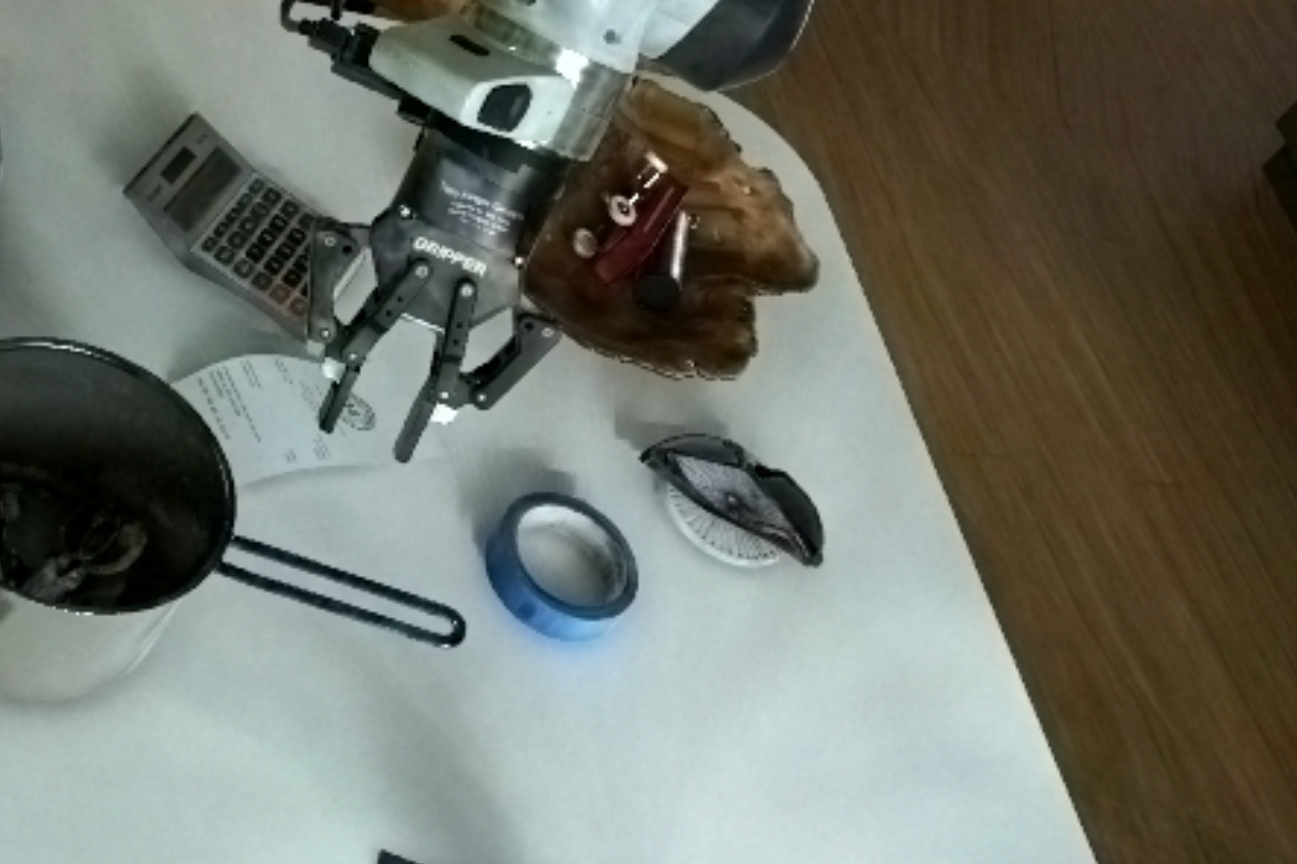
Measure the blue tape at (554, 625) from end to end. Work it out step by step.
Physical size ≈ 9.4 cm
Opposite edges: (506, 512), (614, 620)
Size in pixels = √((614 − 506)² + (620 − 512)²) = 153 px
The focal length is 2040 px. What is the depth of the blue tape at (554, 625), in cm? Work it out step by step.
Depth = focal length × physical size ÷ size in pixels = 2040 × 9.4 ÷ 153 = 125.3 cm
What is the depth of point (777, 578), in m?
1.362
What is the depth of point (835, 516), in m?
1.421
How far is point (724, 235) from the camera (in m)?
1.497
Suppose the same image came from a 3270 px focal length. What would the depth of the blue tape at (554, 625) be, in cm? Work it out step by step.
Depth = focal length × physical size ÷ size in pixels = 3270 × 9.4 ÷ 153 = 200.9 cm
